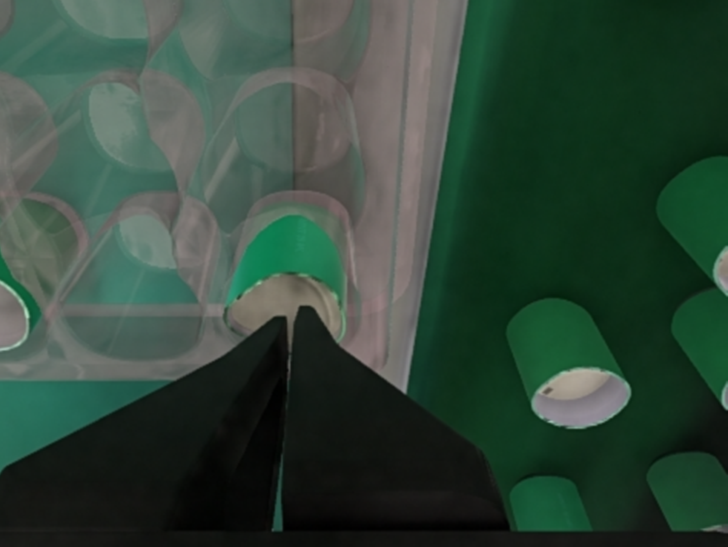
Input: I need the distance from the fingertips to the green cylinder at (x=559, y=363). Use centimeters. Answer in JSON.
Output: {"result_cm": 9.2}
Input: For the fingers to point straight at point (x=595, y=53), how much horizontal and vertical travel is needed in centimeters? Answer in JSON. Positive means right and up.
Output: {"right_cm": 8.1, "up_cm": 5.8}
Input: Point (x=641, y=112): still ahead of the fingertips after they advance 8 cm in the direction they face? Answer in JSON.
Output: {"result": false}
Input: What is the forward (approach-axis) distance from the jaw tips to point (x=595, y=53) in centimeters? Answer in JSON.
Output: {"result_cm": 4.9}
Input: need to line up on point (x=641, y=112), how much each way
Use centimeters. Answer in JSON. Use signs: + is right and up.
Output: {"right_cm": 9.9, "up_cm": 4.1}
